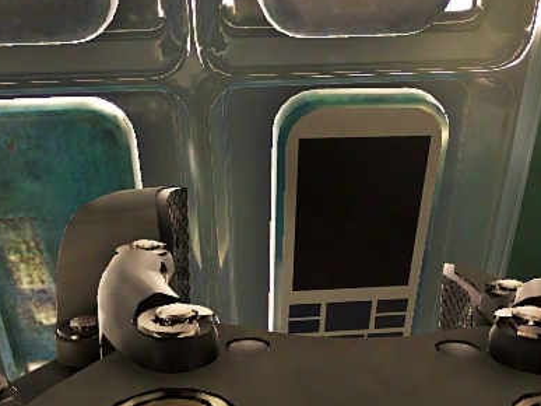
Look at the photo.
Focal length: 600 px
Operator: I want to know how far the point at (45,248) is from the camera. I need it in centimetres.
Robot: About 18.7 centimetres.
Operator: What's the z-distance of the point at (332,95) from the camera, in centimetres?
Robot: About 17.3 centimetres.
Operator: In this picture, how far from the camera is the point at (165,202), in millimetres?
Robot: About 116 millimetres.
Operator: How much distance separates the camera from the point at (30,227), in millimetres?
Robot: About 183 millimetres.
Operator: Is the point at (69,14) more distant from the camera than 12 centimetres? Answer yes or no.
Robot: Yes.
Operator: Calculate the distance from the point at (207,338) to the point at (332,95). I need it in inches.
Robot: About 4.6 inches.
